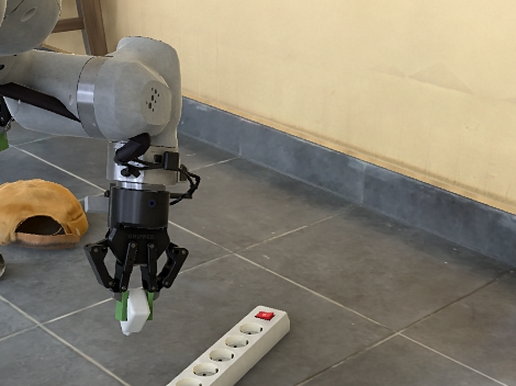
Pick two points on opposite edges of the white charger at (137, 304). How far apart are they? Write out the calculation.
Real span ~ 6.2 cm
Opposite edges: (130, 333), (141, 289)
Span in the image = sqrt((141 - 130)**2 + (333 - 289)**2) = 45 px
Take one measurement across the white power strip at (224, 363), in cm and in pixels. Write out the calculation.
Real span ~ 6.4 cm
Opposite edges: (209, 348), (239, 379)
Span in the image = sqrt((239 - 209)**2 + (379 - 348)**2) = 43 px
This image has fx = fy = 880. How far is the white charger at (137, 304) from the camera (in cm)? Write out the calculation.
Depth = focal length * real span / span in the image = 880 * 6.2 / 45 = 121.2 cm
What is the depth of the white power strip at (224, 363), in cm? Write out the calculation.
Depth = focal length * real span / span in the image = 880 * 6.4 / 43 = 131.0 cm
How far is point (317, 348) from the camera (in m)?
1.369
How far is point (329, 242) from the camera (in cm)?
171.7
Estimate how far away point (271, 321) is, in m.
1.363
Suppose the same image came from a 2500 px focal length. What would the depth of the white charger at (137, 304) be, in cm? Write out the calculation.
Depth = focal length * real span / span in the image = 2500 * 6.2 / 45 = 344.4 cm
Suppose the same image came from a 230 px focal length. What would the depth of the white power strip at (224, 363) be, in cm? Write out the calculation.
Depth = focal length * real span / span in the image = 230 * 6.4 / 43 = 34.2 cm
